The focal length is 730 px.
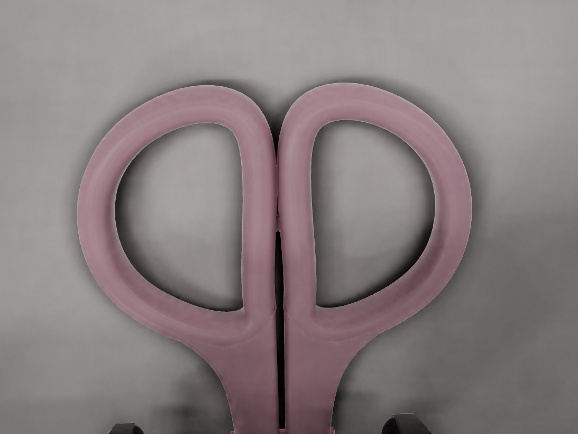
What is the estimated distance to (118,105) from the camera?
10.6 cm

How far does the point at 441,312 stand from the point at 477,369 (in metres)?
0.013

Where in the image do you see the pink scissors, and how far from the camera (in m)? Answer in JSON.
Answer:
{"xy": [309, 421], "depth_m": 0.116}

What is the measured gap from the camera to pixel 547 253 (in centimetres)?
11.6

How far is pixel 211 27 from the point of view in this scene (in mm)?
103

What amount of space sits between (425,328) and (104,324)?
0.170 ft

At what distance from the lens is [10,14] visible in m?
0.101

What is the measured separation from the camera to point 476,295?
11.8 cm

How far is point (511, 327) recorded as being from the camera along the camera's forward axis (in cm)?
12.0

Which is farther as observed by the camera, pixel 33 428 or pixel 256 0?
pixel 33 428

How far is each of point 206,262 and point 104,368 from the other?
25 millimetres

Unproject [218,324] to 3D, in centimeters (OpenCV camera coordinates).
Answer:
(-1.1, 1.6, 11.1)

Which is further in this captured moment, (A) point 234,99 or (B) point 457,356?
(B) point 457,356

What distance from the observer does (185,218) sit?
0.366 ft

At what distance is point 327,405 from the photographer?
0.115 metres

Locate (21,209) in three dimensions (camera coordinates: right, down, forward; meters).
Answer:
(-0.040, -0.001, 0.110)
